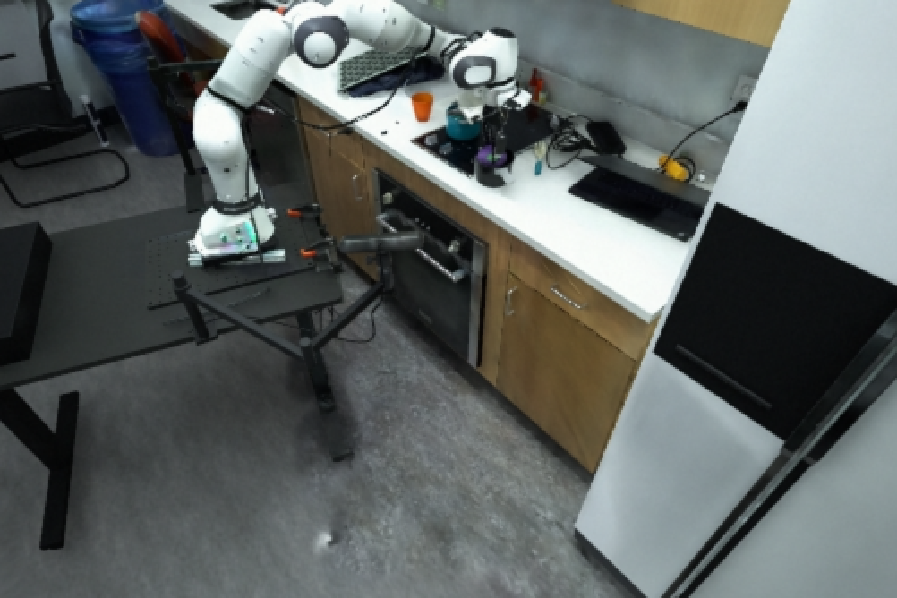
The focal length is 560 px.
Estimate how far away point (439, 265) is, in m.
1.873
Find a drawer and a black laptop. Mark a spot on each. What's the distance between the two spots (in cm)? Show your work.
Drawer: pixel (602, 321), depth: about 145.3 cm
Black laptop: pixel (652, 205), depth: about 154.8 cm
Offset in the image plane: about 36.0 cm
Depth offset = 154.8 - 145.3 = 9.5 cm
Total distance = sqrt(offset in the image plane^2 + depth offset^2) = sqrt(36.0^2 + 9.5^2) = 37.2 cm
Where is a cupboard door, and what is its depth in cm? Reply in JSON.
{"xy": [557, 391], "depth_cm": 177.3}
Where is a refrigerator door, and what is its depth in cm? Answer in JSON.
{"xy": [761, 281], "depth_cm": 86.8}
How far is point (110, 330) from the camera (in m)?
1.451
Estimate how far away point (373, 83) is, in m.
2.128
